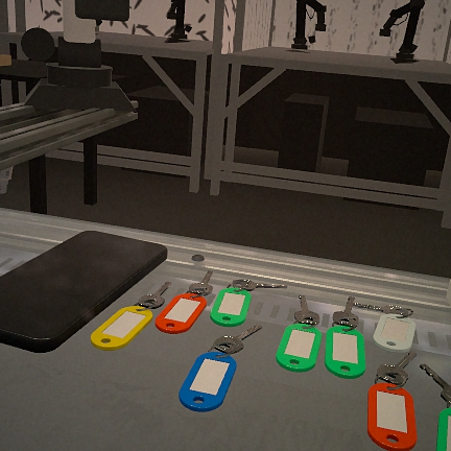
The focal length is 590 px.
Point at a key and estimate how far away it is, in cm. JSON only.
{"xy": [345, 345], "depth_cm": 33.3}
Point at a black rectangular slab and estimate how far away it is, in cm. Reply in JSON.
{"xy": [84, 263], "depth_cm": 39.8}
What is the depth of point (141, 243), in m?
0.44
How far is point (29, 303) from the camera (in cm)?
34.0
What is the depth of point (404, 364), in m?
0.32
